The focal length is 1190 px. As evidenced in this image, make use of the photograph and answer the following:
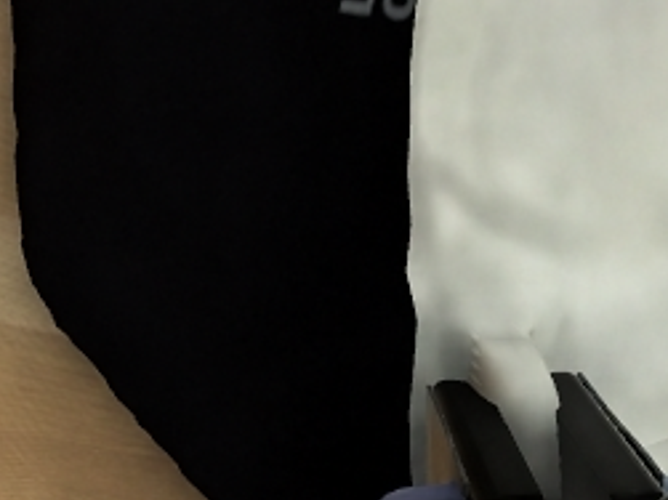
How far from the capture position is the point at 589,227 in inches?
6.62

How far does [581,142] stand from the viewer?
16.5 cm

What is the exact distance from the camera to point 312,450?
283 mm

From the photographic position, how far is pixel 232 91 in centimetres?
23.2

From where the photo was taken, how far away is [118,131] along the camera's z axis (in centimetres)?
23.6

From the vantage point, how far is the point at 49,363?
28.0 centimetres

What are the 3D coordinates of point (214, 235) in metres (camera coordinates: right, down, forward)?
(-0.025, -0.003, 0.248)

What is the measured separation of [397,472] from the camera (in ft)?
0.940

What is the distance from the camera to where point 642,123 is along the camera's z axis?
0.167 meters

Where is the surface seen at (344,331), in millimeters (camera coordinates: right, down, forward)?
(2, 18, 263)

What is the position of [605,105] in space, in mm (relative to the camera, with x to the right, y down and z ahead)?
(37, -20, 165)

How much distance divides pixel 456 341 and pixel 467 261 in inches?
0.42

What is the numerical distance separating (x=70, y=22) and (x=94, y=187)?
35mm

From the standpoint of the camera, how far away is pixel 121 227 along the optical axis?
0.249 metres
